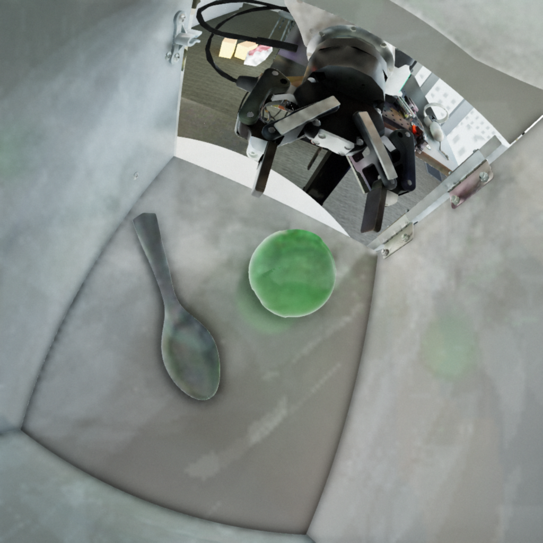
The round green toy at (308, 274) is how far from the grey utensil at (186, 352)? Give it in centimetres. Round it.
10
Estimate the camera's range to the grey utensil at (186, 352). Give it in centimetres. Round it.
18
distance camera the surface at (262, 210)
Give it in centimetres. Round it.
25
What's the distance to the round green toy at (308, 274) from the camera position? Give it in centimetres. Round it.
17
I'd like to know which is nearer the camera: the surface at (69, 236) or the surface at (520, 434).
surface at (520, 434)
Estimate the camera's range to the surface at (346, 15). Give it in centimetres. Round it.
10
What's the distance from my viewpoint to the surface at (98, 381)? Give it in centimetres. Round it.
15
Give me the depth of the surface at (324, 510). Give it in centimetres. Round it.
15
